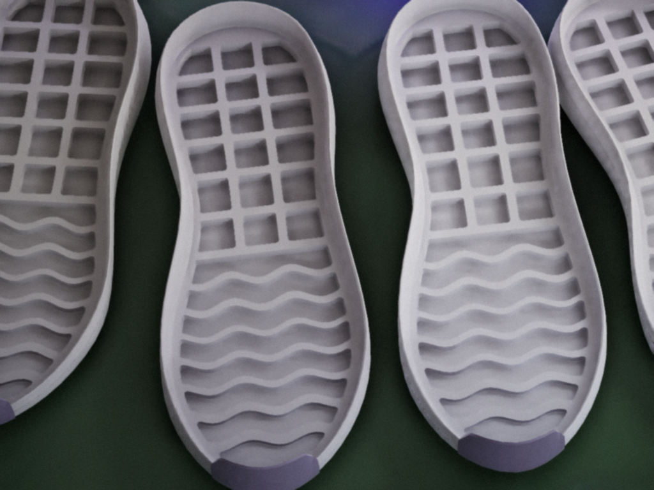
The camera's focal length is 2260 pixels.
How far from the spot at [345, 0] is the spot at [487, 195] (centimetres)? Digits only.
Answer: 12.7
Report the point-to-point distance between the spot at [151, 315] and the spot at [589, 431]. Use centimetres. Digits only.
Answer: 17.6
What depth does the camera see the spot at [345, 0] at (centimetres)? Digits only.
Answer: 97.2
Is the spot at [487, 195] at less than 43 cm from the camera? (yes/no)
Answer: no
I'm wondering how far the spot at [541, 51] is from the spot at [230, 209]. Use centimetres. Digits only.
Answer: 14.6
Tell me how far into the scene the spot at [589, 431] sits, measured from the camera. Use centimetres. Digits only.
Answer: 84.8
